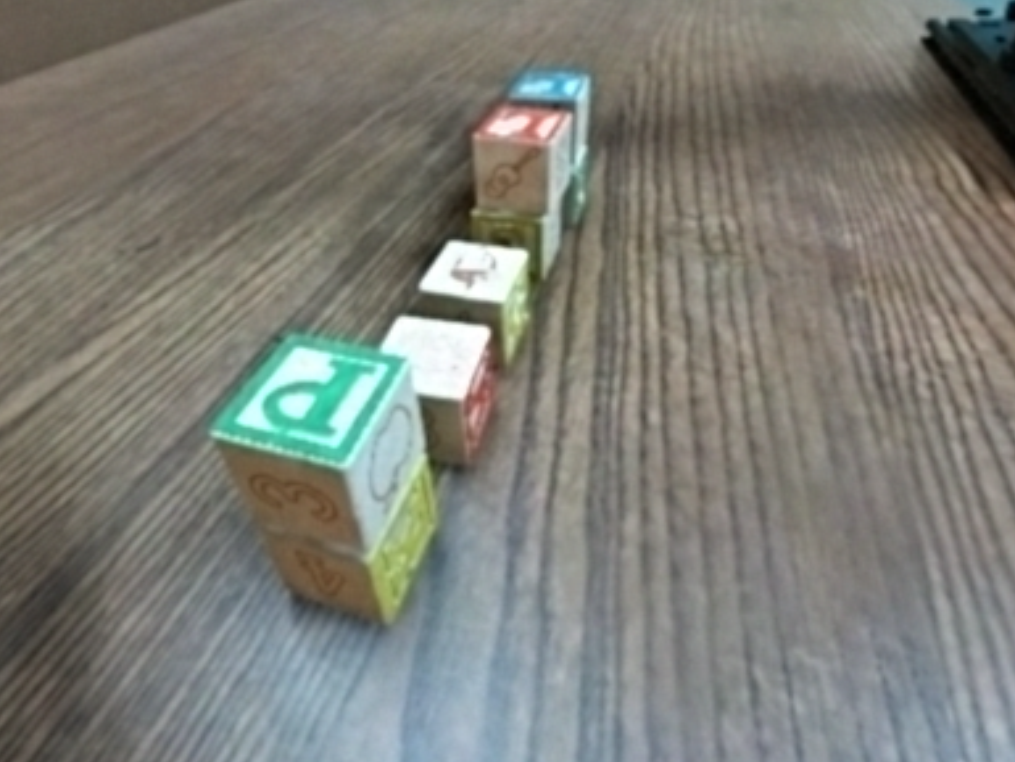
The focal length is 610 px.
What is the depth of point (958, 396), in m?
0.191
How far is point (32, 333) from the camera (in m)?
0.245
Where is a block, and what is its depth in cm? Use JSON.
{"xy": [328, 425], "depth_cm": 11.4}
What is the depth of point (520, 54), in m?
0.518
